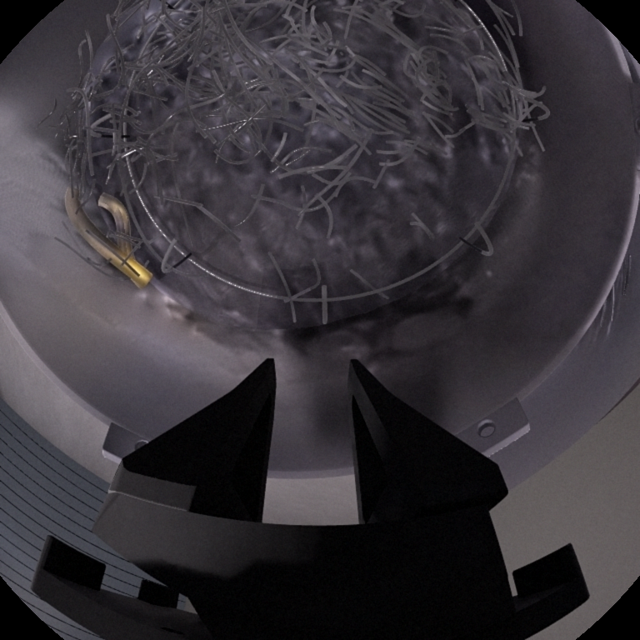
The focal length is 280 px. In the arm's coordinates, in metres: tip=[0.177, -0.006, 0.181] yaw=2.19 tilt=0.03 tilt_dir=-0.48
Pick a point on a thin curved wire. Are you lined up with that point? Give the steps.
Thin curved wire: pixel (472, 232)
Spot straight below the gripper: (317, 279)
Offset right in the picture ≈ 0.099 m
Offset up in the picture ≈ 0.046 m
Picture right, in the arm's axes = (cos(yaw), sin(yaw)) = (cos(2.19), sin(2.19)) = (-0.580, 0.814)
Picture up, in the arm's axes = (-sin(yaw), cos(yaw)) = (-0.814, -0.580)
Move = offset right × picture right + offset up × picture up = 0.099 × (-0.580, 0.814) + 0.046 × (-0.814, -0.580) = (-0.095, 0.054) m
Target = tip + move = (0.177, -0.006) + (-0.095, 0.054) = (0.082, 0.048) m
Length of the move = √((-0.095)² + 0.054²) = 0.109 m
Lined up (within 0.02 m)? 0.109 ≥ 0.02, so no
